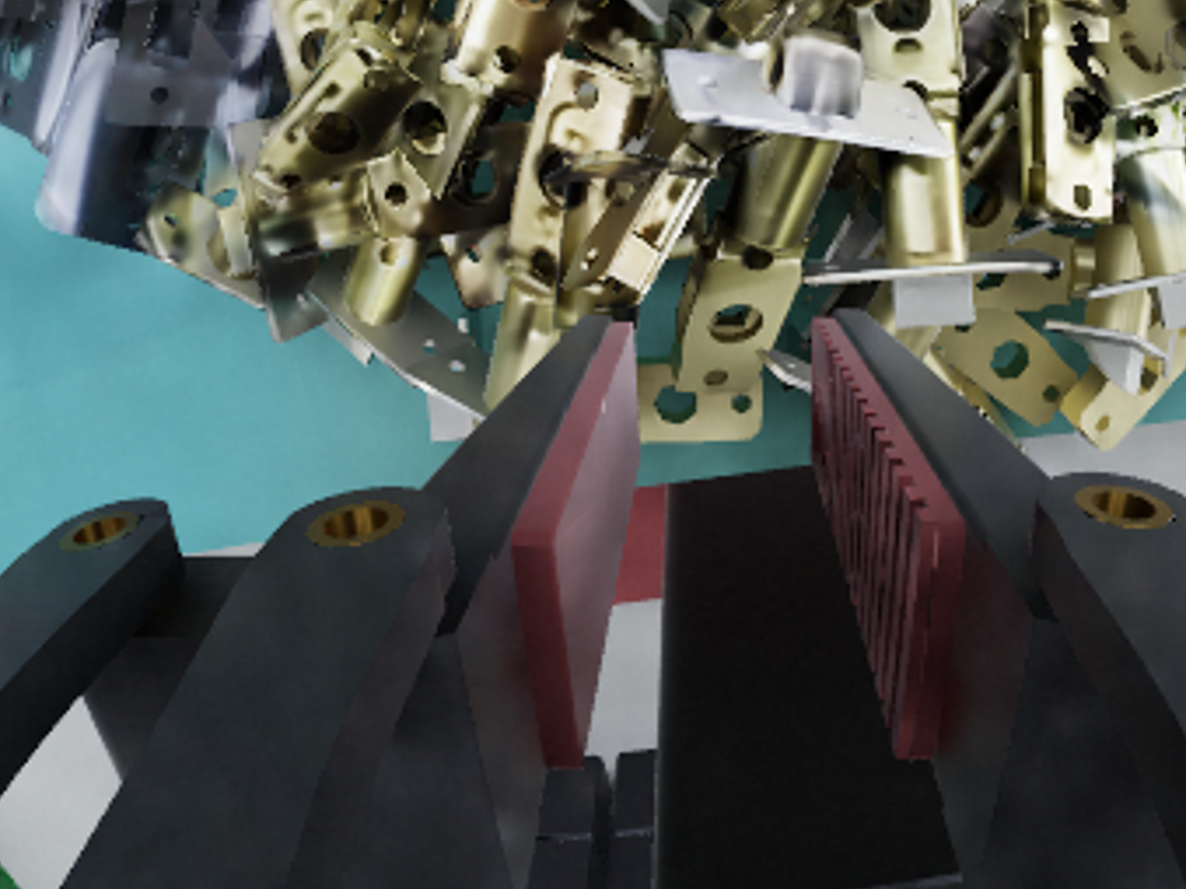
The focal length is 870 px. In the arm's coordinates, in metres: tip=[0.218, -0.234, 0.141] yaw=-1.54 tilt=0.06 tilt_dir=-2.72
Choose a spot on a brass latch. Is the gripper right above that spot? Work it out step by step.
Brass latch: at (942, 281)
Going straight down, the gripper lands at: (710, 279)
Error right in the image ≈ 0.052 m
Error up in the image ≈ 0.000 m
Image right, in the arm's axes = (cos(yaw), sin(yaw)) = (cos(-1.54), sin(-1.54)) = (0.031, -1.000)
Image up, in the arm's axes = (-sin(yaw), cos(yaw)) = (1.000, 0.031)
Move = error right * image right + error up * image up = 0.052 * (0.031, -1.000) + 0.000 * (1.000, 0.031) = (0.002, -0.052) m
Target = tip + move = (0.218, -0.234) + (0.002, -0.052) = (0.220, -0.286) m
Length of the move = sqrt(0.002^2 + (-0.052)^2) = 0.052 m
Lined up (within 0.02 m)? 0.052 >= 0.02, so no
